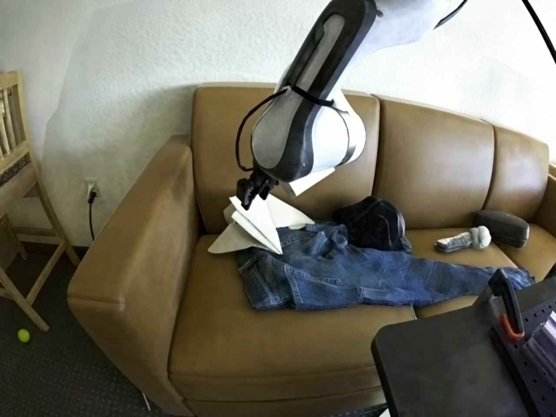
For this image, determine the depth of the spot at 461,33.
Answer: 29.3 inches
Please tell me the depth of the spot at 554,95 as seen from the camera.
Answer: 34.0 inches
Depth estimate for the spot at 478,79, please.
Answer: 33.6 inches
Can you tell how far the black cloth @ 374,230 is from the camera?
Answer: 27.8 inches
What's the depth to the wooden chair @ 25,179?
Answer: 30.3 inches
What's the camera's distance to the dark grey rounded case @ 502,228?
Answer: 30.9 inches
